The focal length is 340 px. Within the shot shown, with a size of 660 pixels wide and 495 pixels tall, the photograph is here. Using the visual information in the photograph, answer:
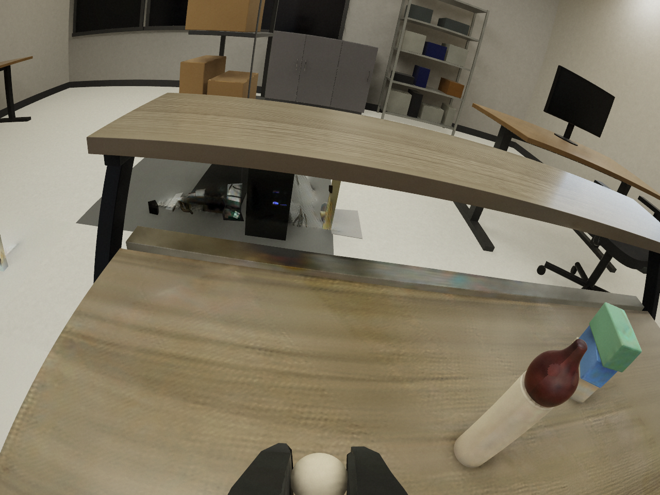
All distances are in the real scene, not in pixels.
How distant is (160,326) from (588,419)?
407 mm

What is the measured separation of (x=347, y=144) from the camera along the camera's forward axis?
295 mm

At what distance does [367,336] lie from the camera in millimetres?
295

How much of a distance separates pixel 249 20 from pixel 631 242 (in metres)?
1.53

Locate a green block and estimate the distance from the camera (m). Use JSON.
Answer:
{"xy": [618, 339], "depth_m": 0.211}

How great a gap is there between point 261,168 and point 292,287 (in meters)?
0.12

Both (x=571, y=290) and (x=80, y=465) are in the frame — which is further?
(x=571, y=290)

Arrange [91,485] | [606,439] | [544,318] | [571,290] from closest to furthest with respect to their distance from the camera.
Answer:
[91,485], [606,439], [544,318], [571,290]

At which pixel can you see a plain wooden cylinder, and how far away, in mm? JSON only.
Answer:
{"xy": [522, 408], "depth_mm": 158}

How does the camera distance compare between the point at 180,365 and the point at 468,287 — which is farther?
the point at 468,287

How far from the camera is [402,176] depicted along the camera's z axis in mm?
262

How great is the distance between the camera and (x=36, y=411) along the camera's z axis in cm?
16.3

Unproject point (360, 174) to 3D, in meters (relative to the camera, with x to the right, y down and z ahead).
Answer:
(0.023, -0.057, 0.261)

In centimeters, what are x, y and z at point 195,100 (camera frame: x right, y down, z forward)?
(-15.7, -17.2, 35.4)

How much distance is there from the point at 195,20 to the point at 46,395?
60.08 inches

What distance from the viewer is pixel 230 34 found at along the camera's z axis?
120.8 cm

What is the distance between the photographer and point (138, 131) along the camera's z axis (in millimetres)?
250

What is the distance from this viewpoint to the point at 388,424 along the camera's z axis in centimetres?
22.6

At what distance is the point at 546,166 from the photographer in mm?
429
